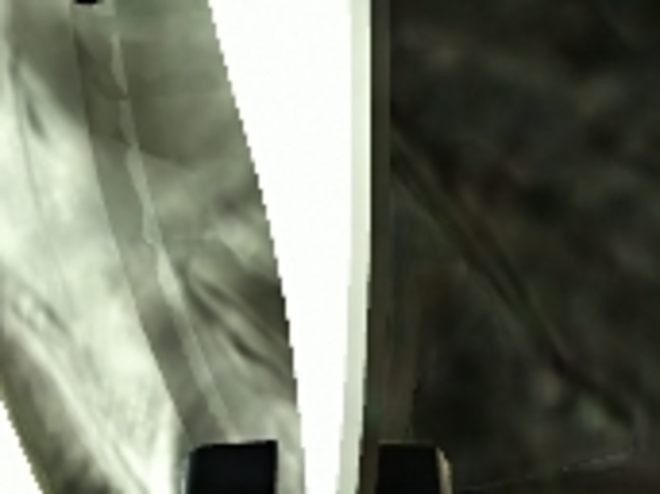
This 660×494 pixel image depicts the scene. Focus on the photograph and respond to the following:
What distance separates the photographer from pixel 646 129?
0.23m

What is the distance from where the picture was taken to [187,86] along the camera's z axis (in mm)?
352

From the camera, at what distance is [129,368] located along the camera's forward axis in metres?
0.34

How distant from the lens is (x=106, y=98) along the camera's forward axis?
1.141 feet

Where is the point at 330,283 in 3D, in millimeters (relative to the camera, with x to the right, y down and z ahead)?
(0, 2, 118)

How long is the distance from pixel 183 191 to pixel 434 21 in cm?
13.4

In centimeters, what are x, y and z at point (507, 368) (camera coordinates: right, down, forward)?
(1.9, 1.3, 21.9)

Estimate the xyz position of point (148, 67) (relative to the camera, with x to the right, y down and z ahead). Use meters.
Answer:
(-0.032, -0.032, 0.352)

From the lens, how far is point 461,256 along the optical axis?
0.21 metres

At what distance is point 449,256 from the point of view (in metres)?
0.21

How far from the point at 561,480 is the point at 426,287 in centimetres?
3.9

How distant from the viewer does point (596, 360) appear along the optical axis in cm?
22.7

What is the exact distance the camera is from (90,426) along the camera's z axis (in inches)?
13.54

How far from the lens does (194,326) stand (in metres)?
0.34

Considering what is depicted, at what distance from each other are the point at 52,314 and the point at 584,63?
14.6 cm
